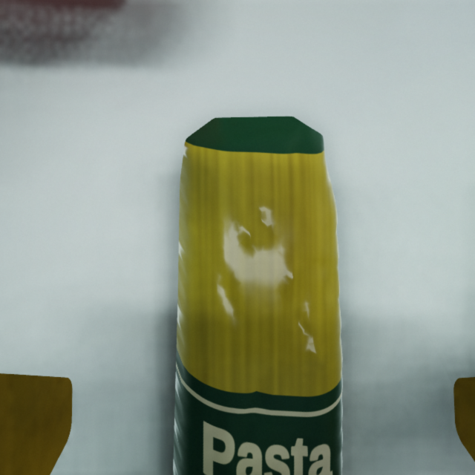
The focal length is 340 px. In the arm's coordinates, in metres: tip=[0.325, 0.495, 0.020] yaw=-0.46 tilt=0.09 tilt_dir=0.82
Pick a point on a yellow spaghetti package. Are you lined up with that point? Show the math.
Yellow spaghetti package: at (254, 264)
Spot straight below the gripper: (248, 348)
Gap right in the picture: about 0.002 m
Gap up in the picture: about 0.037 m
Picture right, in the arm's axes = (cos(yaw), sin(yaw)) = (cos(-0.46), sin(-0.46)) = (0.896, -0.444)
Picture up, in the arm's axes = (-sin(yaw), cos(yaw)) = (0.444, 0.896)
Move = gap right * picture right + gap up * picture up = 0.002 * (0.896, -0.444) + 0.037 * (0.444, 0.896) = (0.018, 0.032) m
Goal = tip + move = (0.325, 0.495) + (0.018, 0.032) = (0.343, 0.527) m
Length of the move = sqrt(0.018^2 + 0.032^2) = 0.037 m
Lined up (within 0.02 m)? 0.037 >= 0.02, so no
